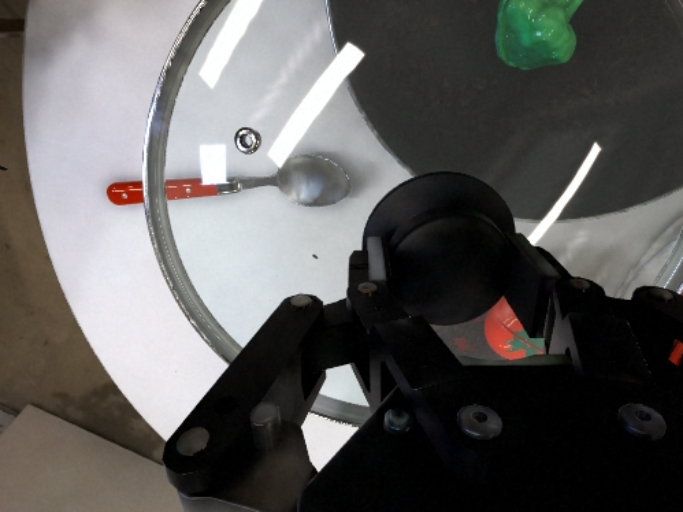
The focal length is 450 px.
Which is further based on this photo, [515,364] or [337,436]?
[337,436]

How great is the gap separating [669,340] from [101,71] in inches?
14.15

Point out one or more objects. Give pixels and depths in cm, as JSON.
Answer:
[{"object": "spoon", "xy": [118, 196], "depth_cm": 34.7}]

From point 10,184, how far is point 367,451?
135.9 centimetres

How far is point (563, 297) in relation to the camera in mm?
118

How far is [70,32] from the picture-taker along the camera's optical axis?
0.307 metres

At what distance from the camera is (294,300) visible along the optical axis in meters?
0.119

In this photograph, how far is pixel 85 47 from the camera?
0.311 meters

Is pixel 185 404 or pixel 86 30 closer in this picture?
pixel 86 30

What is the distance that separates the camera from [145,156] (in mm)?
182

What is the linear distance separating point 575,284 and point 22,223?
54.68 inches

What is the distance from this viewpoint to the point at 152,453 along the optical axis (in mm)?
1557

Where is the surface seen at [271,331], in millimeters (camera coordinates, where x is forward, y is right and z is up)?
(109, -17, -18)

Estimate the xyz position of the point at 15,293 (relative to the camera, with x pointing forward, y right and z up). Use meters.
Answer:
(1.273, -0.924, -0.107)

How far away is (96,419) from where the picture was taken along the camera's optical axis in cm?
148.9

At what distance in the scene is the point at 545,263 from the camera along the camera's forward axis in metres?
0.138

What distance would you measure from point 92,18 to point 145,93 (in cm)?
5.5
